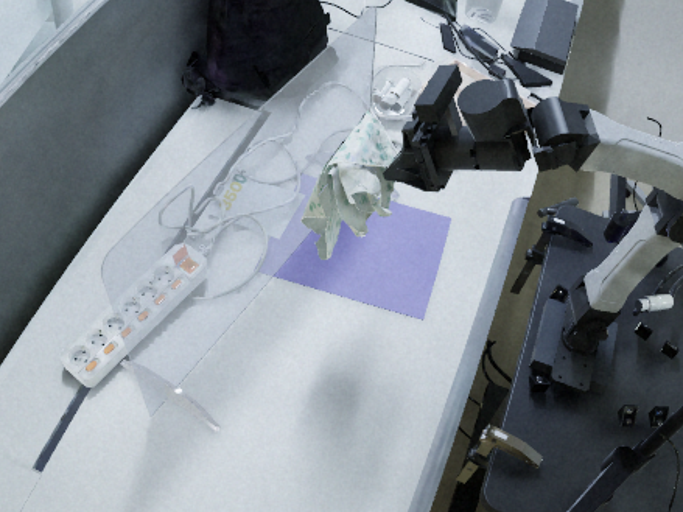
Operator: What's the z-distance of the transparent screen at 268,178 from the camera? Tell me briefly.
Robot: The transparent screen at 268,178 sits 1.190 m from the camera.
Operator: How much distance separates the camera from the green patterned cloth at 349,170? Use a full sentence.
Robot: Measured from the camera, the green patterned cloth at 349,170 is 0.974 m away.
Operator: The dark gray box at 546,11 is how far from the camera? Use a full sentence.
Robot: From the lens, the dark gray box at 546,11 is about 1.946 m away.
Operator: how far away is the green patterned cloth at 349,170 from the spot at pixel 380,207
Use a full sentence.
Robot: The distance separating the spot at pixel 380,207 and the green patterned cloth at 349,170 is roughly 0.068 m.
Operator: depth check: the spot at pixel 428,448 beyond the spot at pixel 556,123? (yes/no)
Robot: yes
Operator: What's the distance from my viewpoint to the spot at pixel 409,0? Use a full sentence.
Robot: The z-distance from the camera to the spot at pixel 409,0 is 1.971 m.
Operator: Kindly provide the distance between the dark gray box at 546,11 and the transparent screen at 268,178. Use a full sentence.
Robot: Measured in 3D, the distance from the dark gray box at 546,11 to the transparent screen at 268,178 is 1.147 m.
